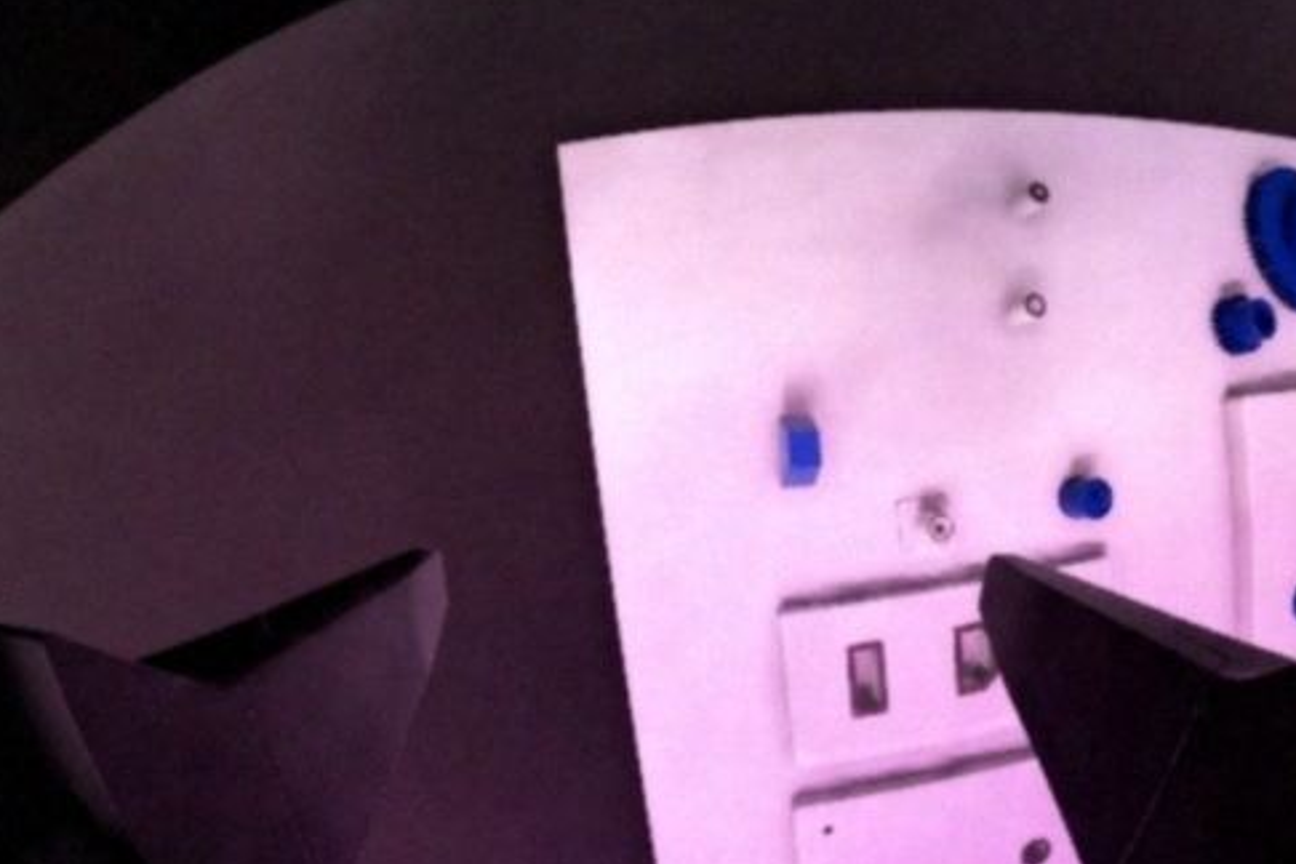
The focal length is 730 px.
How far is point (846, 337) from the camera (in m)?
0.222
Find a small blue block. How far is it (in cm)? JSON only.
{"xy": [793, 452], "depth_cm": 19.8}
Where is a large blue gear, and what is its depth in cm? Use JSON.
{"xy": [1289, 222], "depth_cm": 20.0}
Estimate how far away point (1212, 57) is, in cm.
21.8
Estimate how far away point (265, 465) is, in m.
0.235
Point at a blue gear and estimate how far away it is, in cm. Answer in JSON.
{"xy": [1241, 329], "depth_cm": 20.3}
